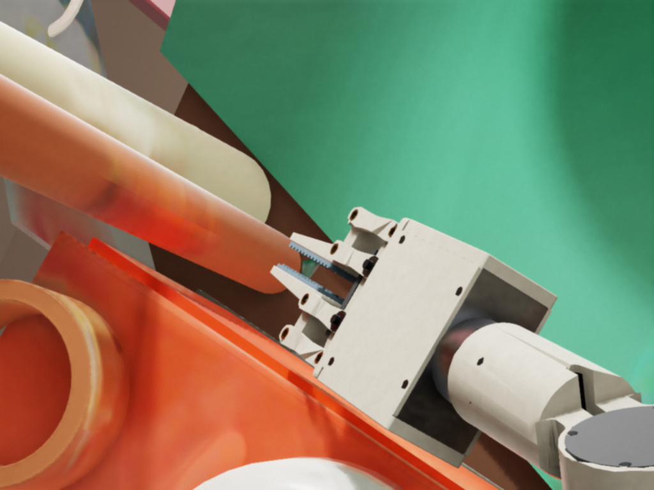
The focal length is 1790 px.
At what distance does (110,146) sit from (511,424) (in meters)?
0.259

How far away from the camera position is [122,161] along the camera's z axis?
2.696 ft

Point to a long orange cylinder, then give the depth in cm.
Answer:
(191, 224), 91.1 cm

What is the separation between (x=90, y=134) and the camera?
31.20 inches

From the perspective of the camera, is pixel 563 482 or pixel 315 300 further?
pixel 315 300

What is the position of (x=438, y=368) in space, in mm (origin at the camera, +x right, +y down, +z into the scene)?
(44, 49, 707)

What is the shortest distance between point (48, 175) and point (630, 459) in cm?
30.1

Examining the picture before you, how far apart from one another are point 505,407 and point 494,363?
23 millimetres

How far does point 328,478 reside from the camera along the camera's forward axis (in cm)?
77.3

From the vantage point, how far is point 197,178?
3.225ft

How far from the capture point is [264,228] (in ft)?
3.369

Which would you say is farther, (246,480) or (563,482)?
(246,480)

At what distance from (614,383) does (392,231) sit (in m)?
0.186

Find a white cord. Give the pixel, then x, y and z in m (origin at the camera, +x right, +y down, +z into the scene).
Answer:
[57,24], at (-0.154, -0.126, 1.025)

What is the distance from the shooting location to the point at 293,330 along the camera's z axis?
82.8 centimetres

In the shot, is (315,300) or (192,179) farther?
(192,179)

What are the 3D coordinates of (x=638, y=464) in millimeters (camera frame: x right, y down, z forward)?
(100, 71, 577)

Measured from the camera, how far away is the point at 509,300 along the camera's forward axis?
0.720 m

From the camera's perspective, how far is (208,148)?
3.288 ft
